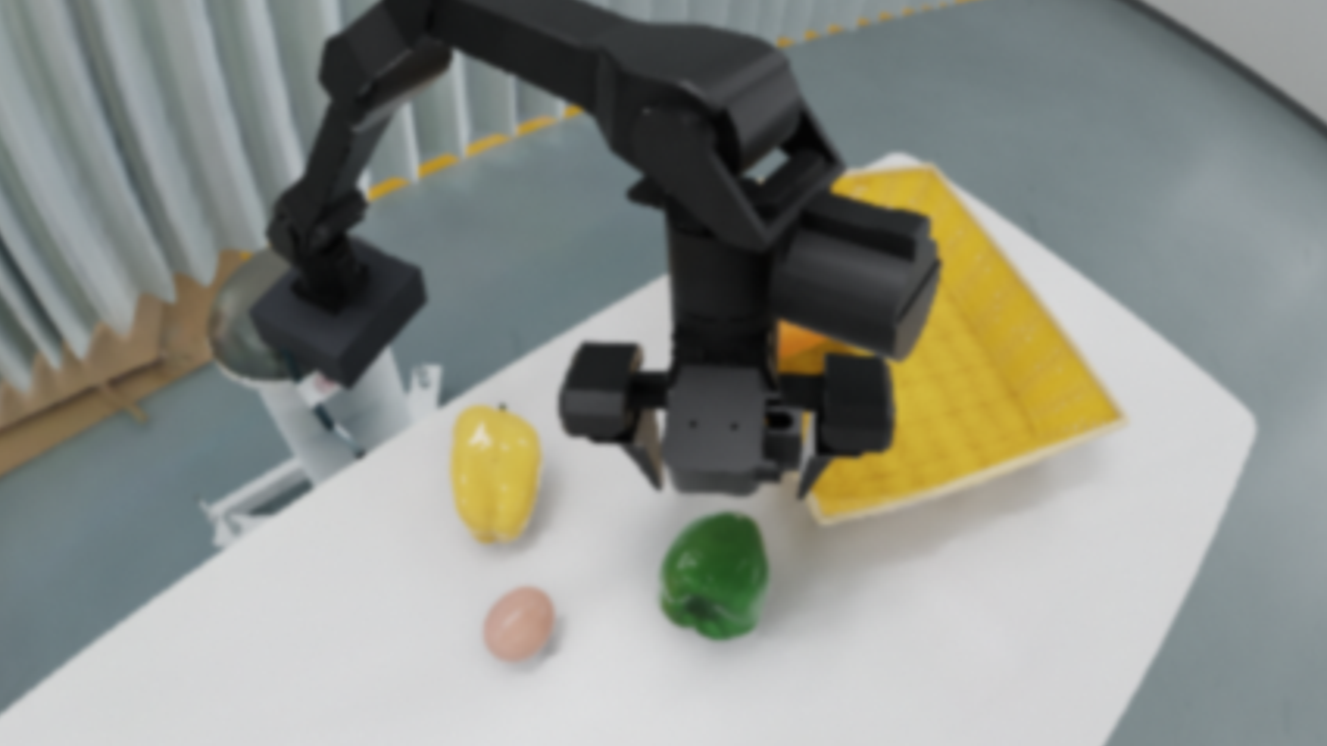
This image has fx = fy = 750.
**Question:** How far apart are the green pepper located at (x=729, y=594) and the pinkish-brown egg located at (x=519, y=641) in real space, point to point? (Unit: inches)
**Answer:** approx 5.8 inches

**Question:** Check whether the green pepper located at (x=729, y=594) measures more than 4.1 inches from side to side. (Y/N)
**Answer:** N

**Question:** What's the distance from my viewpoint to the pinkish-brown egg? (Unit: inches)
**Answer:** About 18.5 inches.

